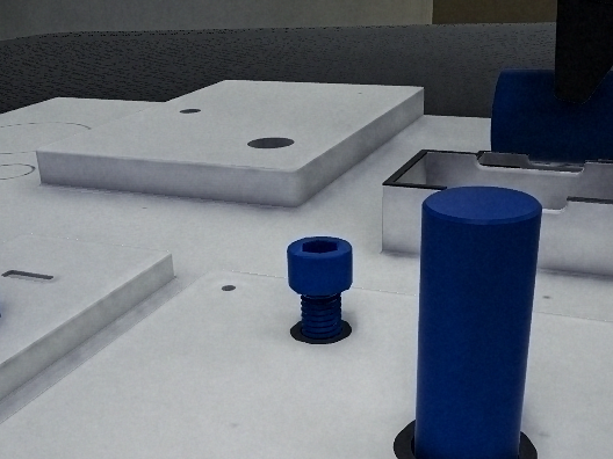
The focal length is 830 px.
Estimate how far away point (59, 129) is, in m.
0.40
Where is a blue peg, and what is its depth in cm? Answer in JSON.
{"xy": [463, 319], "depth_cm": 11.4}
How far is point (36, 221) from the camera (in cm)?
27.3
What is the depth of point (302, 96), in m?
0.38
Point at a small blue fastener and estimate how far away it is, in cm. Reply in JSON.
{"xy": [316, 270], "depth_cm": 16.0}
